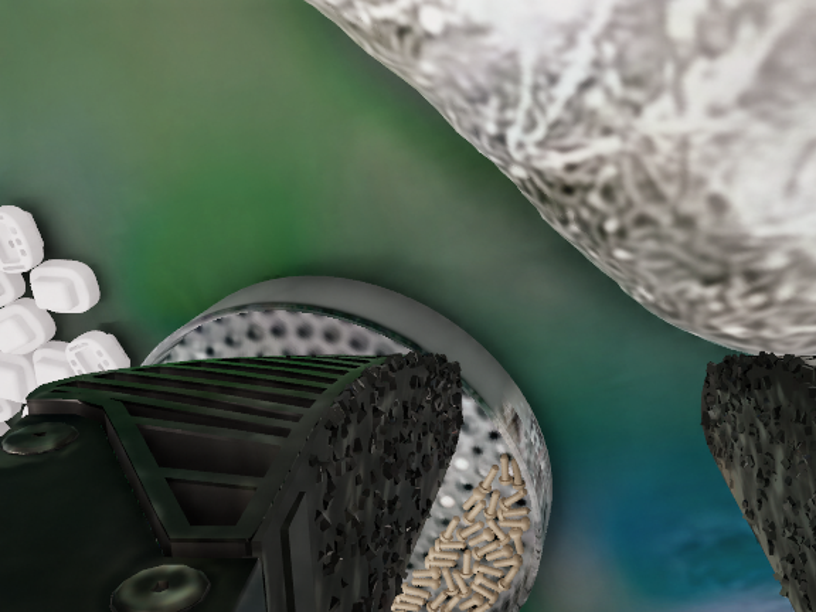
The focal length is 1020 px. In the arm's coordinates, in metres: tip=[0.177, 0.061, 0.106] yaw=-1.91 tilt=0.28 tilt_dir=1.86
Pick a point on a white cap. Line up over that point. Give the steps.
White cap: pixel (63, 284)
Spot straight below the gripper: (648, 187)
Error right in the image ~ -0.151 m
Error up in the image ~ -0.048 m
Image right, in the arm's axes = (cos(yaw), sin(yaw)) = (cos(-1.91), sin(-1.91)) = (-0.333, -0.943)
Image up, in the arm's axes = (-sin(yaw), cos(yaw)) = (0.943, -0.333)
Move = error right * image right + error up * image up = -0.151 * (-0.333, -0.943) + (-0.048) * (0.943, -0.333) = (0.005, 0.158) m
New position = tip + move = (0.177, 0.061) + (0.005, 0.158) = (0.182, 0.219) m
Distance to move = sqrt(0.005**2 + 0.158**2) = 0.158 m
Lined up before the move (within 0.02 m)? 0.158 >= 0.02, so no
